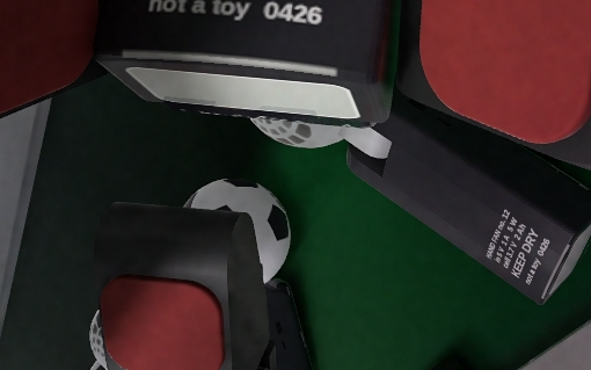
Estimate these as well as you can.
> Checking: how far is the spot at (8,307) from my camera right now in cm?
It's roughly 106.0 cm from the lens.
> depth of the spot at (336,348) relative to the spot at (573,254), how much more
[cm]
Depth difference is 20.3 cm.
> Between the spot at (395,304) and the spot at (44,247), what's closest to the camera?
The spot at (395,304) is nearer.
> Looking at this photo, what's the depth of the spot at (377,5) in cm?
Depth: 13.5 cm.
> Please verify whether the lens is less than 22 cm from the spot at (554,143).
yes
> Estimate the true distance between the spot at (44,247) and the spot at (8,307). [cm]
Best guess: 20.5 cm.
